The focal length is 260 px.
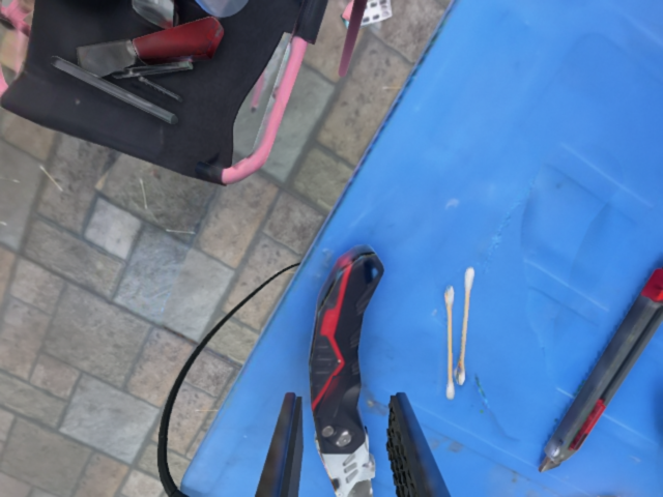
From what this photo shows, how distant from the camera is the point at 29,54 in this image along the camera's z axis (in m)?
0.291

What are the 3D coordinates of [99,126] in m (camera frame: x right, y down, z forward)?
(-0.259, -0.136, 0.296)

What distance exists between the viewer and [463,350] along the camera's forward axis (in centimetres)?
14.7

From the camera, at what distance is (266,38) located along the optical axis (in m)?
0.287

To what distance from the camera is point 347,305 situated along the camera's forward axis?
12.0 centimetres

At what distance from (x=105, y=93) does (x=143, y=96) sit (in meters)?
0.044

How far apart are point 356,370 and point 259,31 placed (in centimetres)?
34.9

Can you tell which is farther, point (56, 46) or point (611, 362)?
point (56, 46)

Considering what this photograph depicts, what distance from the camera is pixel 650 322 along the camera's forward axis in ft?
0.447

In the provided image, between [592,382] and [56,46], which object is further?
[56,46]

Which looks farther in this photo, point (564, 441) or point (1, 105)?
point (1, 105)

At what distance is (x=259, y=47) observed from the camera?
291mm

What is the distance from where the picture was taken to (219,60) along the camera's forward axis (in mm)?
296

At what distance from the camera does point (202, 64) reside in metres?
0.297

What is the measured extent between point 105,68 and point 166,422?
1.179 feet

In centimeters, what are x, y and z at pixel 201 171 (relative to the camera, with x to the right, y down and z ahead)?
(-14.8, -8.8, 30.1)

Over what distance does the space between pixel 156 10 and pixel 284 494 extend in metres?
0.385
